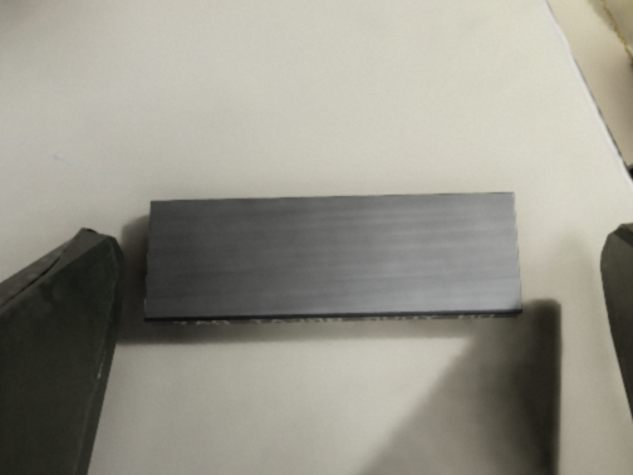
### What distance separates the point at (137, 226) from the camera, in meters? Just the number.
0.168

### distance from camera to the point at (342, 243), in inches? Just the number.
6.2

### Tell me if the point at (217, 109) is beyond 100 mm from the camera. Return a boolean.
true

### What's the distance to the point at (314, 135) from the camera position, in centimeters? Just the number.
16.9

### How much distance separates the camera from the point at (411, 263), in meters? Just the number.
0.156

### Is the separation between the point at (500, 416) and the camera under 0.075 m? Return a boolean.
false

